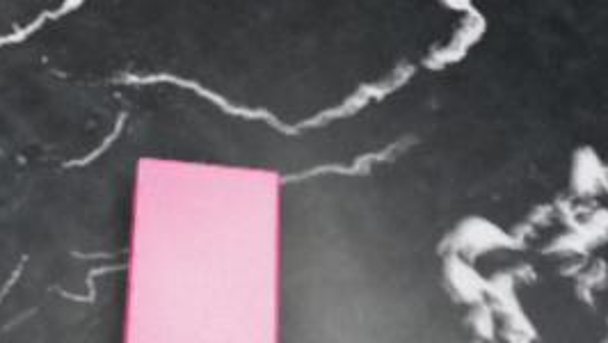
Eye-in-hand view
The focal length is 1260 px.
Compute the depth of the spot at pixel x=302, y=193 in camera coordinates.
23.2 cm
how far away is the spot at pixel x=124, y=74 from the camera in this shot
23.7 cm
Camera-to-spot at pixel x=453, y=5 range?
26.2 cm
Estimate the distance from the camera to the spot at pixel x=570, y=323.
23.0 cm
